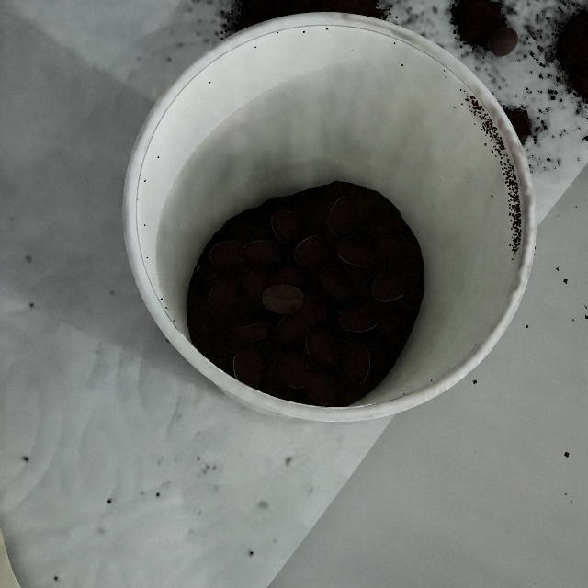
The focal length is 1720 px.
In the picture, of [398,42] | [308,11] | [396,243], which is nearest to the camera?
[398,42]

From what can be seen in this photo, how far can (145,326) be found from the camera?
0.473 m

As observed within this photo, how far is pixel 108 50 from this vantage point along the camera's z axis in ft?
1.600

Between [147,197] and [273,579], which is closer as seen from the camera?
[147,197]

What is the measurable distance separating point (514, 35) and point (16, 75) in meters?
0.142

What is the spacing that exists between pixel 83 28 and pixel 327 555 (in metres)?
0.163

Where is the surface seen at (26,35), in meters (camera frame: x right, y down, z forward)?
(-0.076, -0.073, 0.486)

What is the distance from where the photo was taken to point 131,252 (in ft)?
1.176

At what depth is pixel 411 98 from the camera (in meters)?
0.395

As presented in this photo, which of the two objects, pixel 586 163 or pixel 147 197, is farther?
pixel 586 163

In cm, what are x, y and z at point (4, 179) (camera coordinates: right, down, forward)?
(-8.1, -3.2, 47.8)

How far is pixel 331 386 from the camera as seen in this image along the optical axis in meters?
0.455

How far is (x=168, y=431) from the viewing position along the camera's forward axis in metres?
0.467

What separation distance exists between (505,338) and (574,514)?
52 millimetres

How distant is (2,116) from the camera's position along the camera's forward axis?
48.2 centimetres

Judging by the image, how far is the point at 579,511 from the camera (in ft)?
1.547

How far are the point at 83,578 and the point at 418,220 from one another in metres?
0.130
